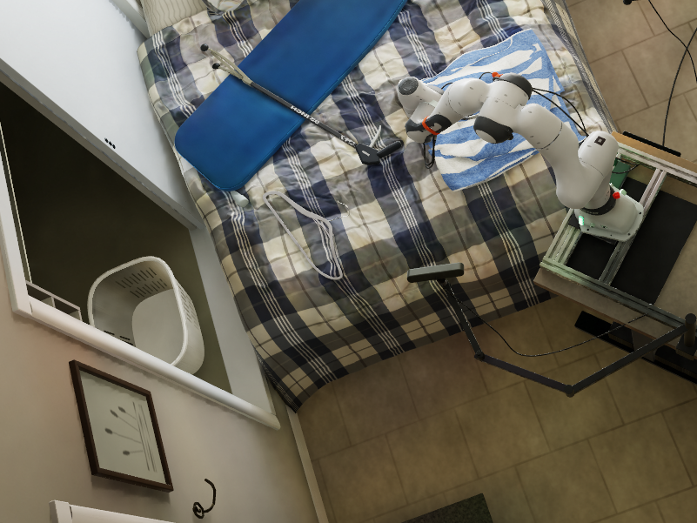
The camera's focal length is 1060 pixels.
From the camera, how far is point column 381, row 376? Reply in plain English.
Looks like 4.34 m.

Which one's further back, the black mat located at column 640, row 265 or the blue ironing board located at column 369, row 7? Reply in plain English.
The blue ironing board is more distant.

distance from camera to point column 653, row 469? Reply in plain English.
Depth: 3.93 m.

The black mat located at column 640, row 265 to the blue ironing board located at column 369, row 7, how far? Reply in plain English.
Around 1.46 m, point to point.

Camera-to-point column 336, row 151 range? Reply in plain English.
About 3.90 m from the camera.

Not the pixel distance, the real one: how far is point column 239, row 106 from point column 336, row 151? Reply in plain English.
Roughly 0.45 m.

